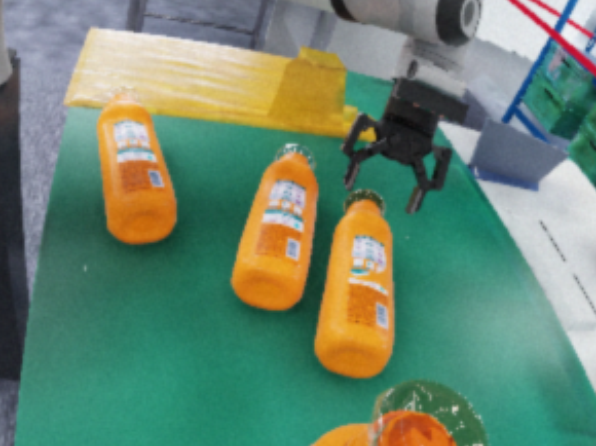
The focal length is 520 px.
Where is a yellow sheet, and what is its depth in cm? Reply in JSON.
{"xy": [299, 95], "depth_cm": 91.8}
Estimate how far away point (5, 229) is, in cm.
83.5
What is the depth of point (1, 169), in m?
0.748
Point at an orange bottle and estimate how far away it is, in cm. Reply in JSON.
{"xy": [352, 346], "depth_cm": 52.7}
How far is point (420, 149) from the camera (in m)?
0.642
